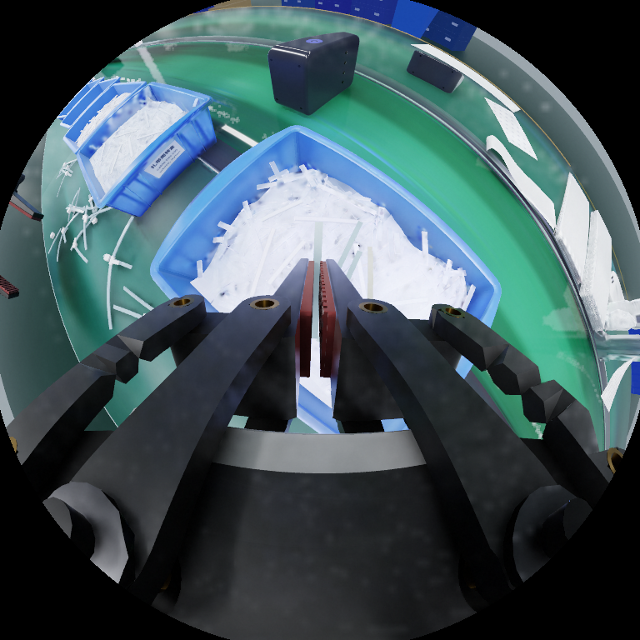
Operator: The gripper must shift which way to line up with the black box located at 305,67, left or right?
Robot: In the photo, the black box located at 305,67 is found to the left of the gripper.
Operator: how much further forward from the jaw tips to the black box located at 305,67
(in cm)
Robot: In the pointing direction, the distance still to close between the jaws and the black box located at 305,67 is 13.8 centimetres.
Operator: In the picture from the camera on the wrist, what's the up/down difference between the black box located at 305,67 and the gripper's direction line? (in cm)
Robot: Measured in the wrist cam image, the black box located at 305,67's vertical distance from the end effector's aim line is 23.2 centimetres up.
